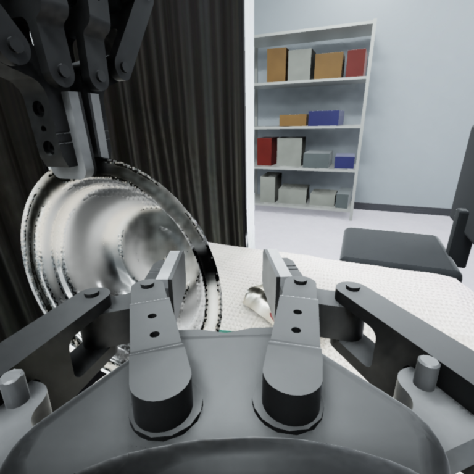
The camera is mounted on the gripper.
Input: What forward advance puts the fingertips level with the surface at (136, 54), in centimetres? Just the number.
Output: 4.1
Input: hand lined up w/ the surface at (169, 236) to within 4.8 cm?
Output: yes
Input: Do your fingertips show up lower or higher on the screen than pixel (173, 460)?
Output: higher
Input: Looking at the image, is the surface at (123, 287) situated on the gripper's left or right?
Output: left
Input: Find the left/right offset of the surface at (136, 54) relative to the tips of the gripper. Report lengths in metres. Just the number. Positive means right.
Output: -0.045
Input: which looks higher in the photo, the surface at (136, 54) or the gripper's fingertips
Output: the surface at (136, 54)
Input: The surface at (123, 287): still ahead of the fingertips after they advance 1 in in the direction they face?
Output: yes
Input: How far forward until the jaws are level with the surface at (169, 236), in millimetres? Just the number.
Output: 48
